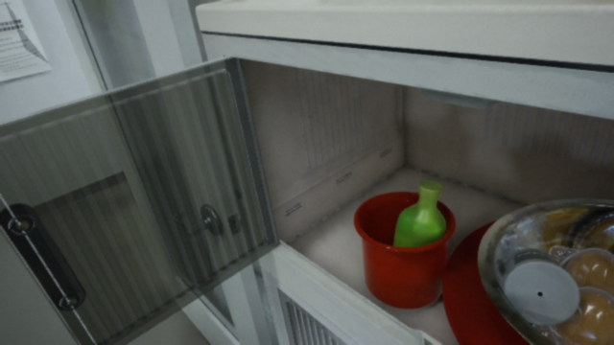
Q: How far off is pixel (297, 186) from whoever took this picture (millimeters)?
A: 460 mm
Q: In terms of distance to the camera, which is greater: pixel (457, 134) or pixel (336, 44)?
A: pixel (457, 134)
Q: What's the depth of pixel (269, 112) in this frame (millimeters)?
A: 400 mm
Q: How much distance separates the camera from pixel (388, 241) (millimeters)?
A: 413 mm
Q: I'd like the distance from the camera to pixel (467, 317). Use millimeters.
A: 320 mm
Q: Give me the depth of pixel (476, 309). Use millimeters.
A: 331 mm
